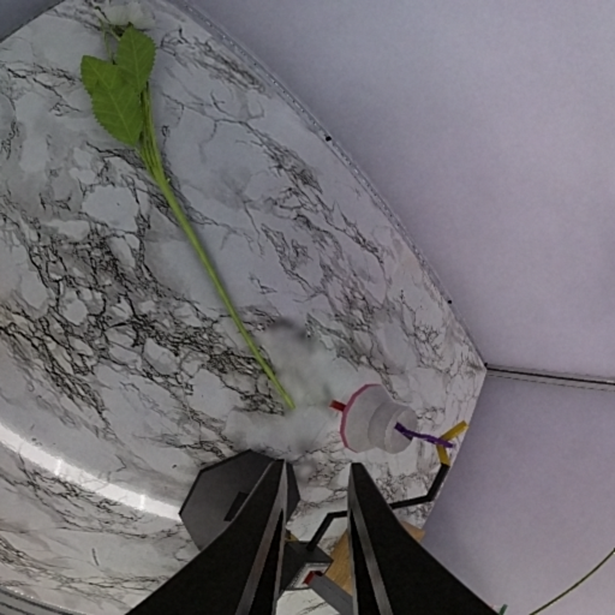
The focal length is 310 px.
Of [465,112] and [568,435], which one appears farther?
[568,435]

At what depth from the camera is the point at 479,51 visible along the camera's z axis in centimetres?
19.5

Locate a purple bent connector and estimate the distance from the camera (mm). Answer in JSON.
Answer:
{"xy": [399, 428], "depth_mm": 237}

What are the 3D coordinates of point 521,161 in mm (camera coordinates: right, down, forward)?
(260, -177, 278)

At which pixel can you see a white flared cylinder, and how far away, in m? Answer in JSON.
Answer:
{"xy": [371, 411], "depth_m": 0.247}

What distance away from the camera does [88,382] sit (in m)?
0.217

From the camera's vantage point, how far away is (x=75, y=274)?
0.210 m

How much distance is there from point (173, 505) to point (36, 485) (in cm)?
14.8

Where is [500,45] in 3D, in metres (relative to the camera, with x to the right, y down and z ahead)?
(0.188, -0.256, 0.177)

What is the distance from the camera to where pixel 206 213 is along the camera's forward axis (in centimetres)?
28.2

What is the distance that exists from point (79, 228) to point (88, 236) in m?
0.011

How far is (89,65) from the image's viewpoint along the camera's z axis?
6.57 inches

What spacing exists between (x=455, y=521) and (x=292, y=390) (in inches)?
25.96

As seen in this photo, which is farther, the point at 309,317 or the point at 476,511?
the point at 476,511

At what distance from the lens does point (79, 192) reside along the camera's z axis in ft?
0.676

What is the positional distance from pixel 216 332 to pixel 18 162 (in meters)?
0.262

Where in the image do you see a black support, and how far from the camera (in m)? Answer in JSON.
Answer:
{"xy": [291, 561], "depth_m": 0.202}

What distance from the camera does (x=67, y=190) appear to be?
199mm

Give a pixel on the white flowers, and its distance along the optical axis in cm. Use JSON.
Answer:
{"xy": [99, 81], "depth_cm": 17.8}

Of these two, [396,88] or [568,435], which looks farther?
[568,435]

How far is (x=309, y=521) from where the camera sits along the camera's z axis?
0.369 meters
